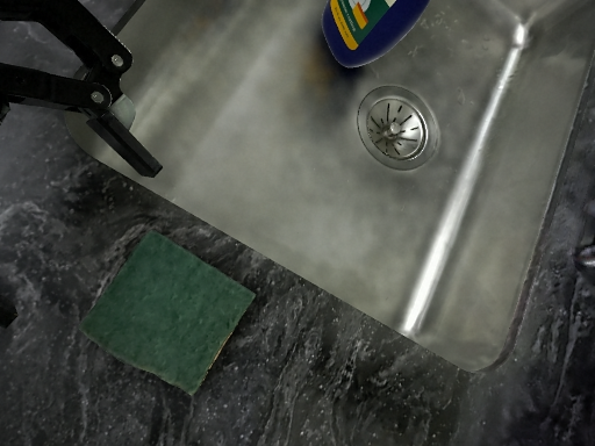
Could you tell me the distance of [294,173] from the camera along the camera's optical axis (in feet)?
1.538

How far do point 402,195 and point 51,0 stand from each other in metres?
0.418

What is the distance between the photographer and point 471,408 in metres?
0.320

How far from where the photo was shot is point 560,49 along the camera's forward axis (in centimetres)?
53.0

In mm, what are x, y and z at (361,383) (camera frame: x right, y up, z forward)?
(47, -117, 296)

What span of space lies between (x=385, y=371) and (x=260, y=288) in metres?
0.113

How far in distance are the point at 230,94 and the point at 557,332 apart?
1.319ft

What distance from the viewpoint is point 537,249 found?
0.380m

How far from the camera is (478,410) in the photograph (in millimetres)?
321

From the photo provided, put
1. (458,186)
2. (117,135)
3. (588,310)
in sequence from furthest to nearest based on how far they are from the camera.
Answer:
1. (458,186)
2. (588,310)
3. (117,135)

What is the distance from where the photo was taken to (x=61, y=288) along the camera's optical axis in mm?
248

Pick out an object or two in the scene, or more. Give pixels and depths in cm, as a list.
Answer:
- sink strainer [403,142]: 54.8 cm

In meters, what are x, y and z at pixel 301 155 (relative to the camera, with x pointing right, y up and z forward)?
(0.005, 0.079, 0.476)

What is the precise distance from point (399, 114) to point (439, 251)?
0.193m

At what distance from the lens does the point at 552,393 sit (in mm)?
346

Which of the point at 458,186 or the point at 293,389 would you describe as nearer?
the point at 293,389

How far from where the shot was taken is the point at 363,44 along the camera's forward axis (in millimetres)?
460

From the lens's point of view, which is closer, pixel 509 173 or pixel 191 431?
pixel 191 431
